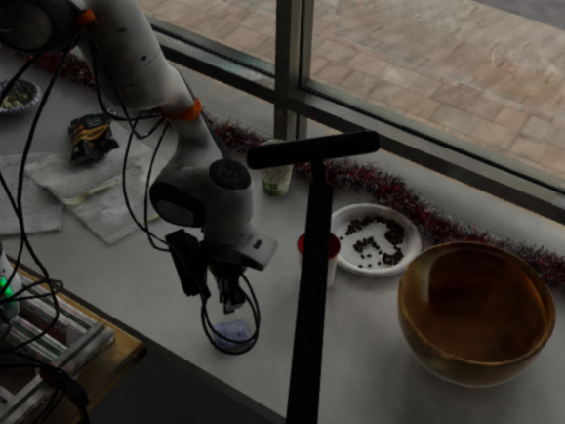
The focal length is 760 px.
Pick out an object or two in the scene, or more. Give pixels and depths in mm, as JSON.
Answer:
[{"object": "wooden bowl", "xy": [489, 337], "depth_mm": 1508}, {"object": "black snack bag", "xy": [84, 142], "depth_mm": 1862}, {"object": "red silver tinsel garland", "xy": [369, 177], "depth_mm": 1796}, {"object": "white plate", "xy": [369, 218], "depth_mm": 1756}]

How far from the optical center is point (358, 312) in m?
1.562

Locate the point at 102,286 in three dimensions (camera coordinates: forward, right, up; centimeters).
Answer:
(159.7, -37.2, -15.5)

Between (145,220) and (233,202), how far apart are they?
0.893 feet

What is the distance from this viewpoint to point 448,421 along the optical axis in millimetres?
1383

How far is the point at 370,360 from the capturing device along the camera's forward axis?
147.7 centimetres

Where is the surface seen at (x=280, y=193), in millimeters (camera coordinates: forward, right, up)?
(1801, -4, 43)

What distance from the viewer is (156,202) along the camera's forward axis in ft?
4.234

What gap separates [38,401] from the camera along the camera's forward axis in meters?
1.314

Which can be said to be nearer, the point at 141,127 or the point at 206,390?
the point at 141,127

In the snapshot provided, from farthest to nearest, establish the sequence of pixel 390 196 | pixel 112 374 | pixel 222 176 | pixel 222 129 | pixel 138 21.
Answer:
pixel 222 129
pixel 390 196
pixel 112 374
pixel 222 176
pixel 138 21

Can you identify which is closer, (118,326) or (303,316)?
(303,316)

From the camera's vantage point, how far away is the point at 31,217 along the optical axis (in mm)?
1735

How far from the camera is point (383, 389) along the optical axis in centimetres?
143.0

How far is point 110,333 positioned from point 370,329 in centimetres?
50.5

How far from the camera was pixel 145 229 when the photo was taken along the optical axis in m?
1.430

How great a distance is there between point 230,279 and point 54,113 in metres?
0.936

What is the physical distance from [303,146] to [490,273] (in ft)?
2.376
